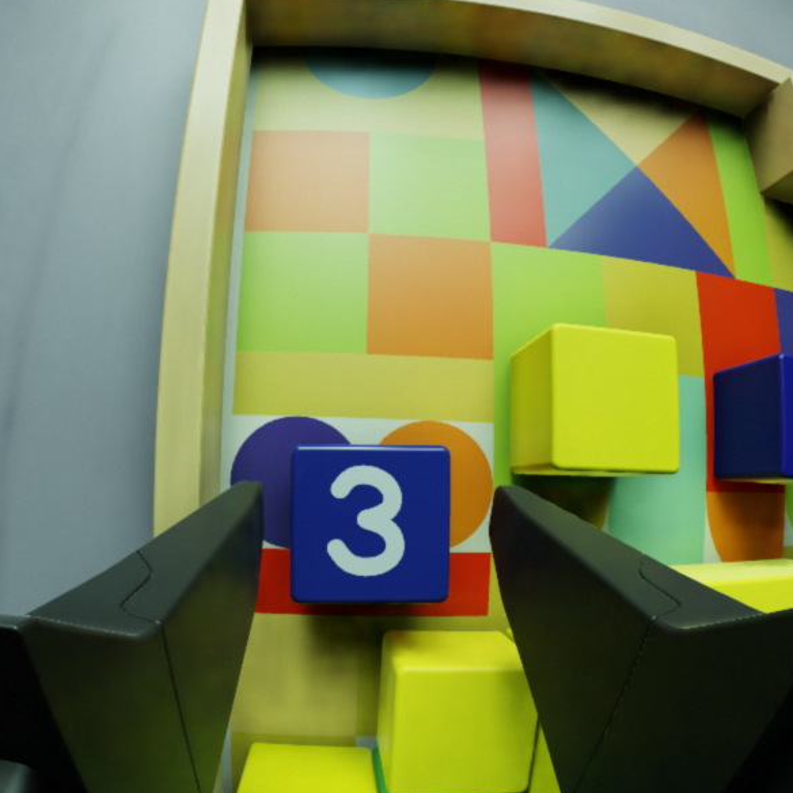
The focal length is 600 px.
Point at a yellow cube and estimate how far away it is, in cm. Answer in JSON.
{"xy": [562, 403], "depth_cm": 10.9}
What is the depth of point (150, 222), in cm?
14.4
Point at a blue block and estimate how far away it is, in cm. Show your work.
Pixel: (365, 537)
Edge pixels: (290, 524), (450, 524)
Size in the image = 450 - 290 = 160 px
True size ≈ 2.9 cm
Distance from the camera = focal length × true size / size in the image = 600 × 2.9 / 160 = 10.9 cm
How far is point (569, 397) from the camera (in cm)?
10.9
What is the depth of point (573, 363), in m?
0.11
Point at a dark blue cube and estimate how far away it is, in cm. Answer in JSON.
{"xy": [758, 416], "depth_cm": 11.9}
